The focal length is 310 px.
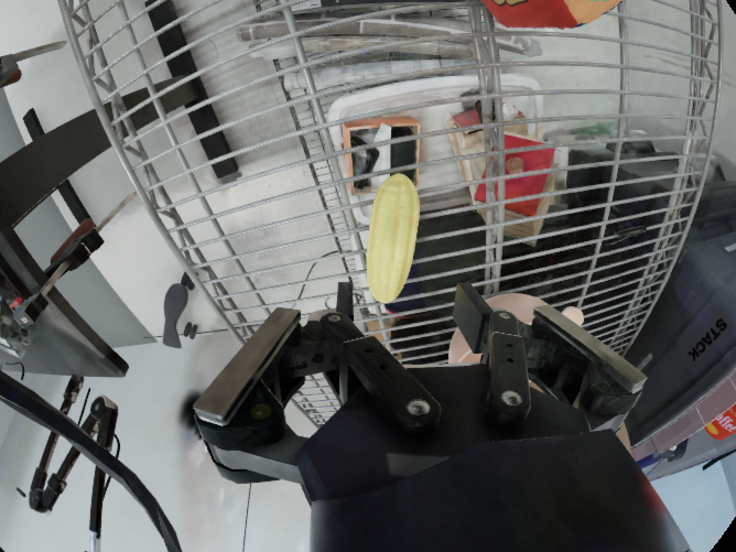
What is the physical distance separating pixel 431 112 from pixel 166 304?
1194 mm

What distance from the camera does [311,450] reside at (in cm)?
6.6

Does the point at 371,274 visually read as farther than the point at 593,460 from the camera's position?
Yes

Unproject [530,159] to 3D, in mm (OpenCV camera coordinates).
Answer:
(228, -160, 377)

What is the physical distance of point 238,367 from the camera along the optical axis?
8.2cm

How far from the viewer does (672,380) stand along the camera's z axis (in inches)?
14.84

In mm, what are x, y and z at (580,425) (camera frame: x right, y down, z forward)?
(60, 42, 68)

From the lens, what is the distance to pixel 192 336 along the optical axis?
1.351 metres

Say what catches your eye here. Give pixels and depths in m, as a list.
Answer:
- yellow corn [388, 235]: 0.196 m
- small orange box [412, 121]: 0.516 m

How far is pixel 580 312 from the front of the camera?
224 mm

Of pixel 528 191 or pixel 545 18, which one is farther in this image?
pixel 528 191

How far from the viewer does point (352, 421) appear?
7.5cm

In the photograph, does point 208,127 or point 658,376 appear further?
point 208,127

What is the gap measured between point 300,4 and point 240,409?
0.655 metres

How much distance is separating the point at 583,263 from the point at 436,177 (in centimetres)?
45.6

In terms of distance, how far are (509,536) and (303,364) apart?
3.97 inches

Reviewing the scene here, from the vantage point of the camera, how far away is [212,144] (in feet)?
2.662

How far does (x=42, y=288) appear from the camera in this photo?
204 mm
